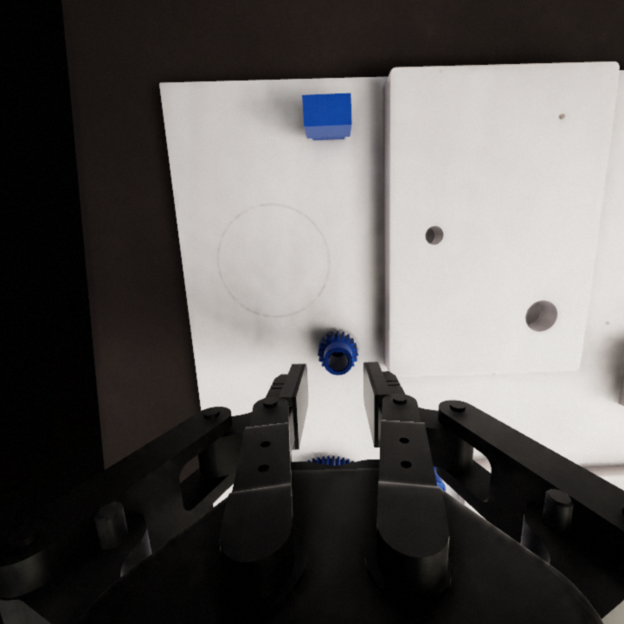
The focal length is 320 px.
Camera-to-blue block at pixel (320, 111) range?
Options: 5 in | 9 in | 14 in
Answer: 5 in
Could you estimate how far the small blue gear at pixel (350, 346) is from the camera?
Options: 32 in | 69 in | 7 in | 15 in
Answer: 7 in
Which of the two, the point at (128, 12) or the point at (617, 526), is further from the camera?
Options: the point at (128, 12) | the point at (617, 526)
Answer: the point at (128, 12)
please estimate depth for the point at (324, 324)
Options: 14 in | 7 in | 4 in | 27 in
Answer: 7 in
Tell me the distance from the viewpoint to the point at (327, 68).
Options: 12 in | 6 in
Answer: 6 in
Which is farther from the spot the photo was taken from, the point at (400, 327) or the point at (215, 531)?
Options: the point at (400, 327) | the point at (215, 531)
Answer: the point at (400, 327)
